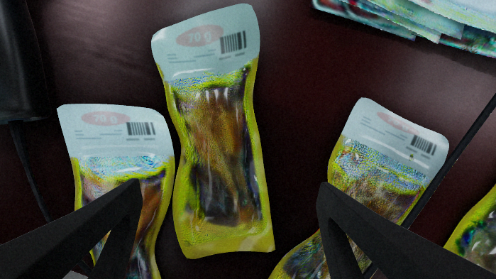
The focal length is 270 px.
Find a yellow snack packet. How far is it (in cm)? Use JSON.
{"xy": [219, 135], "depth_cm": 19.1}
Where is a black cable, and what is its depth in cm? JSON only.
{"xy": [475, 130], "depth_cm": 16.3}
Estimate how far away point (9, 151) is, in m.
0.215
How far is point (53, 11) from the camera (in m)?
0.219
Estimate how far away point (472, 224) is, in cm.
19.9
